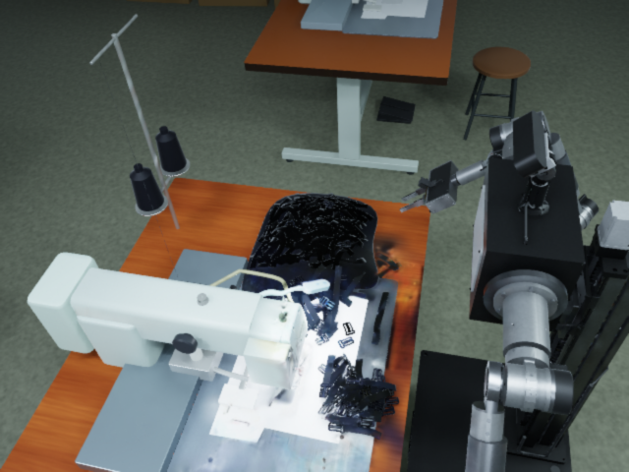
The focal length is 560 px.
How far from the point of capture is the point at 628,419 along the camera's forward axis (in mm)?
2196

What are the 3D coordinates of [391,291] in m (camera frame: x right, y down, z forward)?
(0.240, 0.172, 1.738)

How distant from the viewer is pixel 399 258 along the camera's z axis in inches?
72.35

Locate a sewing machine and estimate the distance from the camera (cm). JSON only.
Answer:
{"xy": [150, 390], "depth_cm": 151.0}

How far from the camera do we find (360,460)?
1385 mm

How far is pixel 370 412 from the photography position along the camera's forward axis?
1.463 metres

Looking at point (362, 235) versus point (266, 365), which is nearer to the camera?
point (266, 365)

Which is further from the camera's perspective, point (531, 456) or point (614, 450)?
point (614, 450)

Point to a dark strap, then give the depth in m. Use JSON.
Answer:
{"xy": [321, 332], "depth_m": 1.636}

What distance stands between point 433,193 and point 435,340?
106.1 centimetres

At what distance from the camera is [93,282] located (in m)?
1.452

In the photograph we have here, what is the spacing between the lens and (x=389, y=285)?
1.754 m

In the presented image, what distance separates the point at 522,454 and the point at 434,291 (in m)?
0.998

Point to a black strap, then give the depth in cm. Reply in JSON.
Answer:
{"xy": [359, 406], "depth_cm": 147.0}

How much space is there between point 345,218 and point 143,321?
75.4cm

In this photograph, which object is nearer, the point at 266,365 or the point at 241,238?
the point at 266,365

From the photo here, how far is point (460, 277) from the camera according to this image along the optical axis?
2.722m

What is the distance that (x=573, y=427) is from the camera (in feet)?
7.171

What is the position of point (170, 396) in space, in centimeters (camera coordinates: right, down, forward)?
(-38.4, 42.9, 149.5)

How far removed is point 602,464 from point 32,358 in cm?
241.1
